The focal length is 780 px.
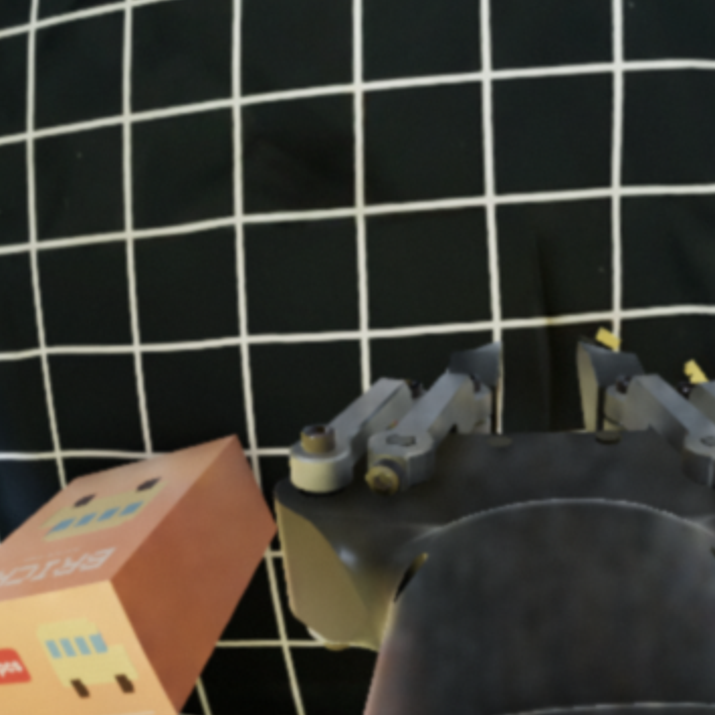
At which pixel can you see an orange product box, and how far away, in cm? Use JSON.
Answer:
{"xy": [176, 534], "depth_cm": 22.4}

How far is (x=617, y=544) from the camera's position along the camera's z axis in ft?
0.27

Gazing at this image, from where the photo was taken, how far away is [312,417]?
0.28m

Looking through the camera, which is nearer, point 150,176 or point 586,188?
point 586,188

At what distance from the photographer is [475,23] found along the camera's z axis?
0.24 m

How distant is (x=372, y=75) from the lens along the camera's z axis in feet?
0.82

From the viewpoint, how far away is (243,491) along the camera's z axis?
27.7 cm

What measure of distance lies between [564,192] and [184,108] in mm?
137

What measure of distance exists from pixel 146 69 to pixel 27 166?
0.06 m

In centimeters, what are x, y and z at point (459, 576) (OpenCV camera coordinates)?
(1.1, 2.5, 8.6)

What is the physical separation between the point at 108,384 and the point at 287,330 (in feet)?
0.26

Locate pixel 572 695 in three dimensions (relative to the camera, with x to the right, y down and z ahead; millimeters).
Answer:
(16, 29, 60)

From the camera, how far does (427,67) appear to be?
24.5cm

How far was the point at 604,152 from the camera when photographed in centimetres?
24.1

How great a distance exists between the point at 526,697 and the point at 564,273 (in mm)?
208

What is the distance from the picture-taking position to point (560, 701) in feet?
0.20
